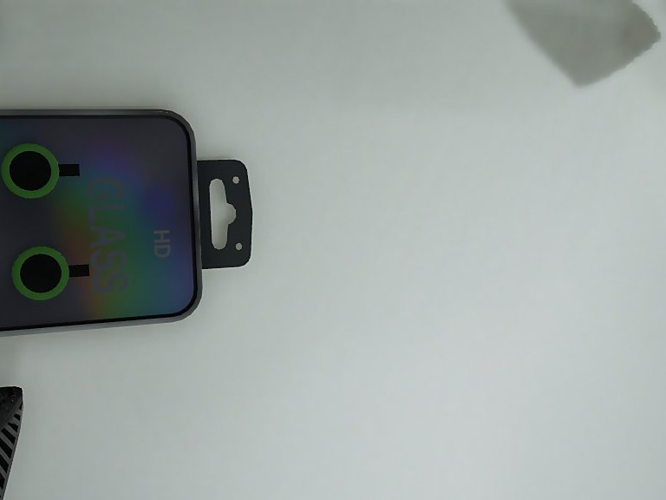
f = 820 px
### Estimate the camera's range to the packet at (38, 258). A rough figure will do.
Approx. 0.20 m

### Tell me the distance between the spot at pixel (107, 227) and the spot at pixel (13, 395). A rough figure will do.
Approx. 0.05 m

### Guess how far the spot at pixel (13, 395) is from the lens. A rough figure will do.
Approx. 0.18 m

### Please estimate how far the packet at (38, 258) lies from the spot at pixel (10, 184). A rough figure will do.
Approx. 0.02 m

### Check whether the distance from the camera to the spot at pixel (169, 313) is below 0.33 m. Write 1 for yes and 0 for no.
1

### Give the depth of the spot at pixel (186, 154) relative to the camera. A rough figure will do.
Approx. 0.21 m

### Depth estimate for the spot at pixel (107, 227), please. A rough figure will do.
Approx. 0.21 m

